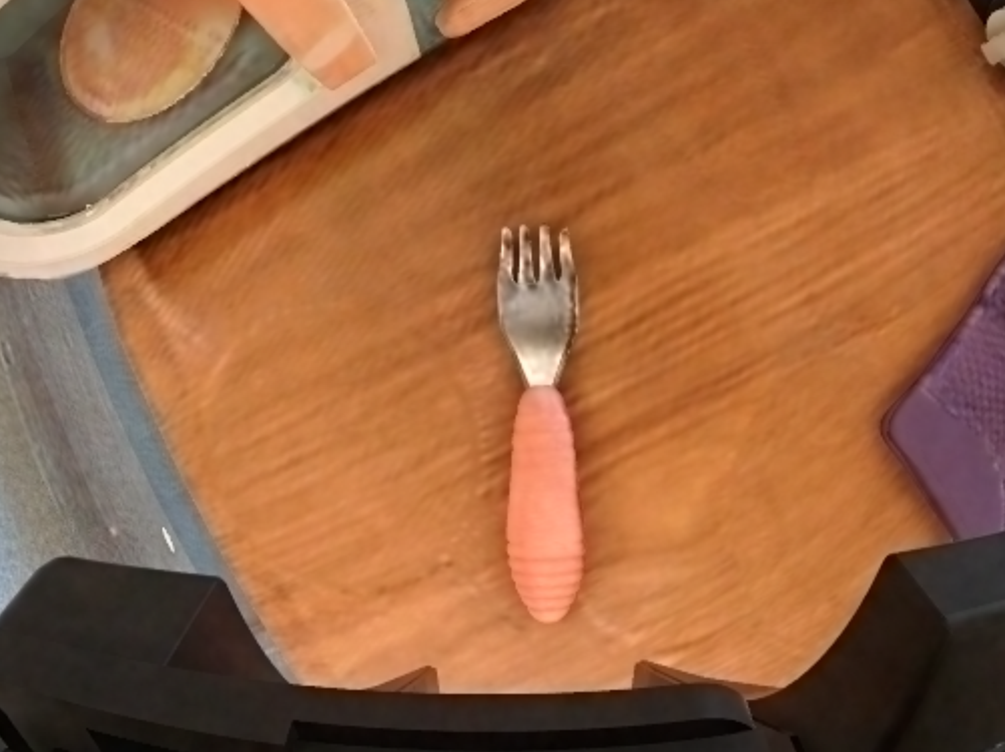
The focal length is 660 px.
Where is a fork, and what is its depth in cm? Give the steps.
Location: (542, 488)
Edge pixels: (537, 283), (551, 621)
Apparent size = sqrt((551 - 537)**2 + (621 - 283)**2) = 338 px
Actual size ~ 11.4 cm
Distance from the camera = focal length * actual size / apparent size = 660 * 11.4 / 338 = 22.3 cm
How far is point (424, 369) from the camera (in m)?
0.222
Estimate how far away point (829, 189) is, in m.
0.219
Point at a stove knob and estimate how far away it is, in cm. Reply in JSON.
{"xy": [1001, 47], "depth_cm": 20.2}
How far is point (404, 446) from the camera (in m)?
0.222
